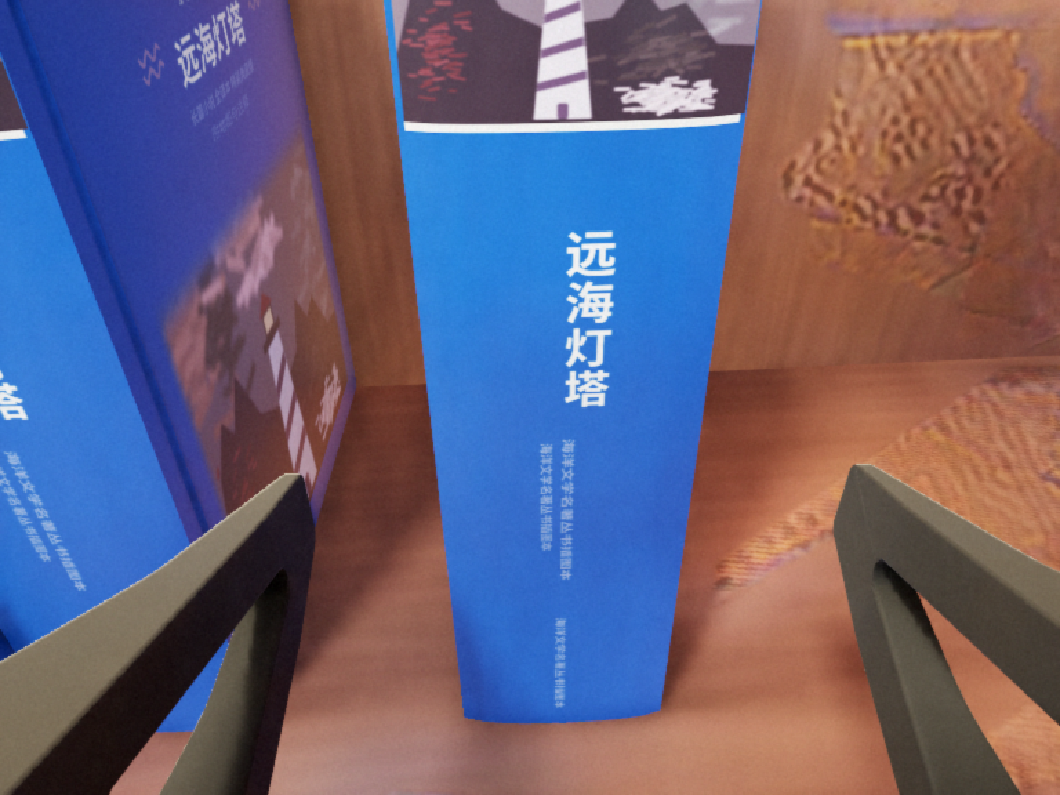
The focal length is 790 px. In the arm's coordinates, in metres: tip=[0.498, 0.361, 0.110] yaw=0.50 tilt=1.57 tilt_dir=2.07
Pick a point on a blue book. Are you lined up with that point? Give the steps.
Blue book: at (538, 144)
Going straight down, the gripper lands: below the picture
Offset right in the picture ≈ -0.004 m
Offset up in the picture ≈ 0.019 m
Picture right, in the arm's axes = (cos(yaw), sin(yaw)) = (cos(0.50), sin(0.50)) = (0.878, 0.479)
Picture up, in the arm's axes = (-sin(yaw), cos(yaw)) = (-0.479, 0.878)
Move = offset right × picture right + offset up × picture up = -0.004 × (0.878, 0.479) + 0.019 × (-0.479, 0.878) = (-0.013, 0.015) m
Target = tip + move = (0.498, 0.361) + (-0.013, 0.015) = (0.485, 0.376) m
Length of the move = √((-0.013)² + 0.015²) = 0.01985 m
Lined up (within 0.02 m)? 0.01985 < 0.02, so yes
